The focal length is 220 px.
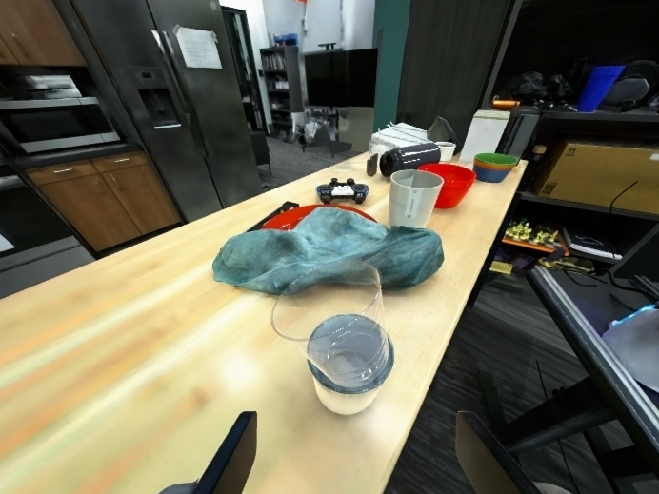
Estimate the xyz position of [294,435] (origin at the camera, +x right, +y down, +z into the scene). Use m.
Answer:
(-0.033, 0.188, 0.209)

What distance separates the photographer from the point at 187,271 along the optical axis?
15.93 inches

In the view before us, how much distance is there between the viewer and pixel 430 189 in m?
0.38

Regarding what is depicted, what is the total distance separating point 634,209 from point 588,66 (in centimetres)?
77.4

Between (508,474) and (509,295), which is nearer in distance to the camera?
(508,474)

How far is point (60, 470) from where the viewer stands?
201 mm

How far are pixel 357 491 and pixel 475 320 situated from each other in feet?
5.11

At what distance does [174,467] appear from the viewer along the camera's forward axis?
0.644 feet

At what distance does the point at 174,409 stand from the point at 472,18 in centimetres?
160.9

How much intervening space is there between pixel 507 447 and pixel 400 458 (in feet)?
1.36

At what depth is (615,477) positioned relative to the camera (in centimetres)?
71.2

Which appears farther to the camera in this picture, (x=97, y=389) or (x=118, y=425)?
(x=97, y=389)

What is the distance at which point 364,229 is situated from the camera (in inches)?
17.28

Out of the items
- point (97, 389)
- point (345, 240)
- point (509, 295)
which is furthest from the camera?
point (509, 295)

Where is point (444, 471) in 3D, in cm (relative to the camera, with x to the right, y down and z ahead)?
(47.4, 92.0, 82.4)

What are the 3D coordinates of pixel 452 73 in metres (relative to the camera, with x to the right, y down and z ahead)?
(0.631, -0.870, 1.090)

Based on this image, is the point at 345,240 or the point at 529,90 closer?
the point at 345,240

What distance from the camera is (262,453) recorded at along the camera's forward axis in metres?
0.20

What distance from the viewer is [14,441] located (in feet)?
0.72

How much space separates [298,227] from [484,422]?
125.7 centimetres

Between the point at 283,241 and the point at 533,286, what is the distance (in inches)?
28.92

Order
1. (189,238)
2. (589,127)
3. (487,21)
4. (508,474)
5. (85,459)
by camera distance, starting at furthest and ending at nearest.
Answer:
(589,127) > (487,21) > (189,238) > (85,459) > (508,474)

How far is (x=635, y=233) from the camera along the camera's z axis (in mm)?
1057
